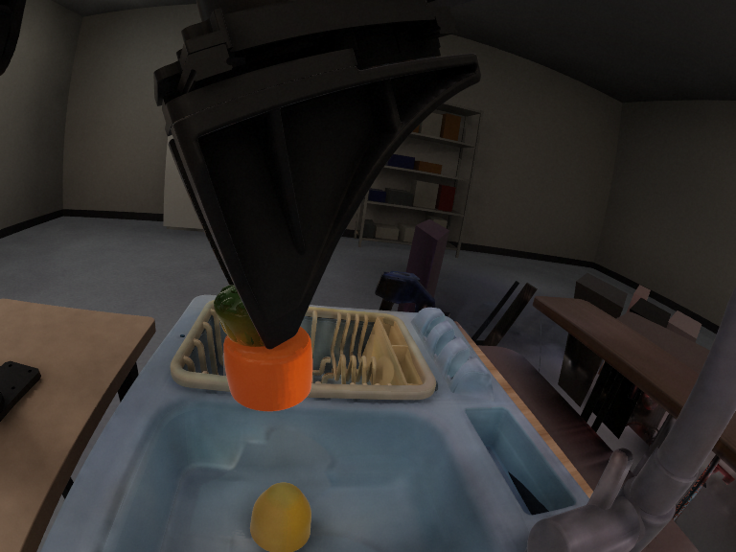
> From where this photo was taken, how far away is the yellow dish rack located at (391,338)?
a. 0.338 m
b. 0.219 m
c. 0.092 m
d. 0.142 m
a
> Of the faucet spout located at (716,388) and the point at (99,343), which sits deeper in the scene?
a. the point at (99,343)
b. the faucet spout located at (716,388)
a
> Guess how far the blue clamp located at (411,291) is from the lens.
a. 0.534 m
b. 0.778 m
a
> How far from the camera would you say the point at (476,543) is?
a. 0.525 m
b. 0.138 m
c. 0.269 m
b
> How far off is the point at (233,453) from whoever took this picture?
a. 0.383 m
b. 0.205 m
b
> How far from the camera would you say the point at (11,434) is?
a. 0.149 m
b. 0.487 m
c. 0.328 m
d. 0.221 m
d
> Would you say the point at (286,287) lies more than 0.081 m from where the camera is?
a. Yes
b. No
a
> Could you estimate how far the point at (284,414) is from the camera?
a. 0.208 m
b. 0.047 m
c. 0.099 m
a
